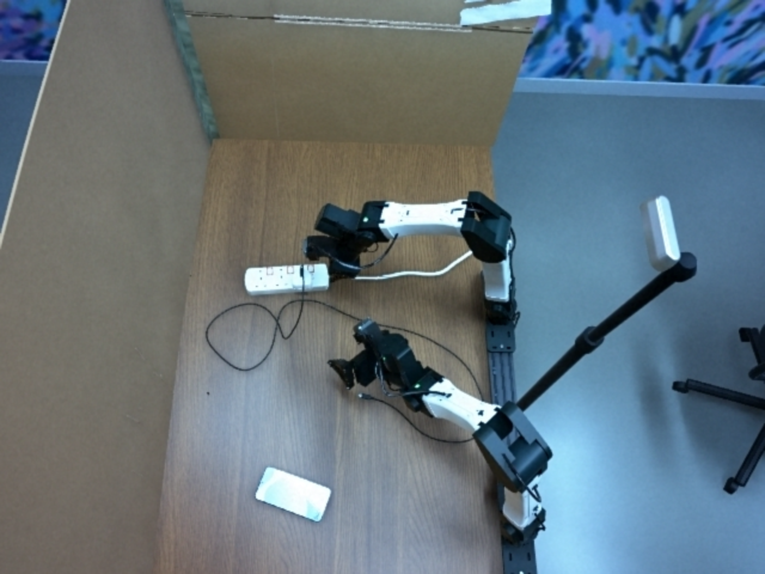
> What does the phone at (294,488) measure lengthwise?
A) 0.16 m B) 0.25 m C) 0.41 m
A
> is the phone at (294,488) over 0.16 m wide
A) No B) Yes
A
